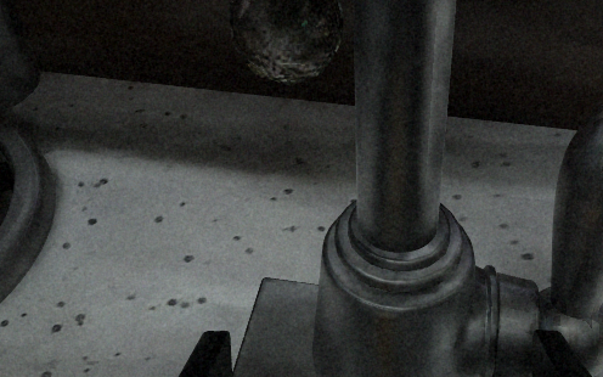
The tap lever @ x=601, y=166 is at a depth of 15.9 centimetres.
The spot at x=536, y=27 is at a depth of 28.2 centimetres.
The hanging utensil @ x=302, y=6 is at a depth of 24.4 centimetres.
The spot at x=507, y=209 is at a depth of 28.3 centimetres.
